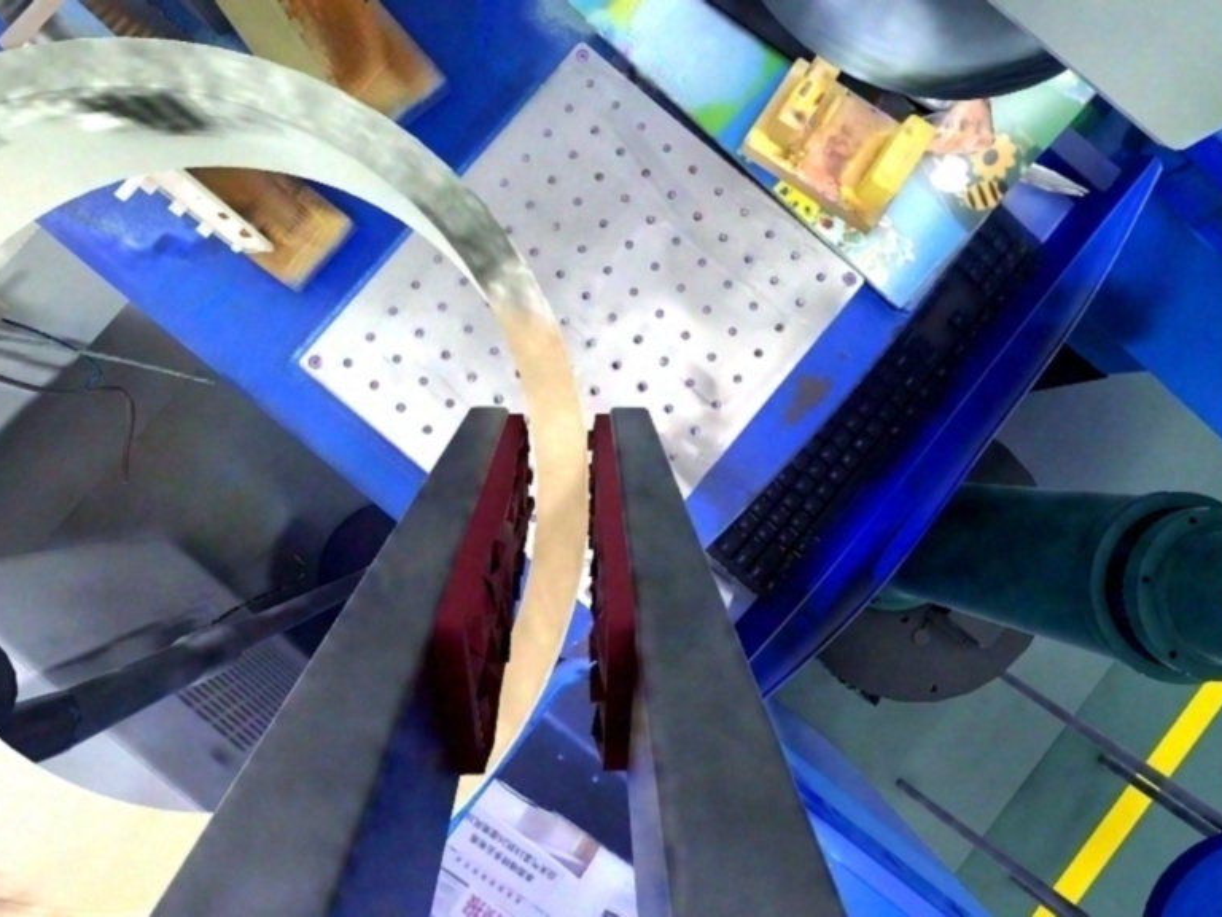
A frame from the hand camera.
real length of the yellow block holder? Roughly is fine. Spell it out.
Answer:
Four inches
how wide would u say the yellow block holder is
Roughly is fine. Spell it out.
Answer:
Three inches
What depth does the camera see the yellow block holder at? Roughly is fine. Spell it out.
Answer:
Fourteen inches
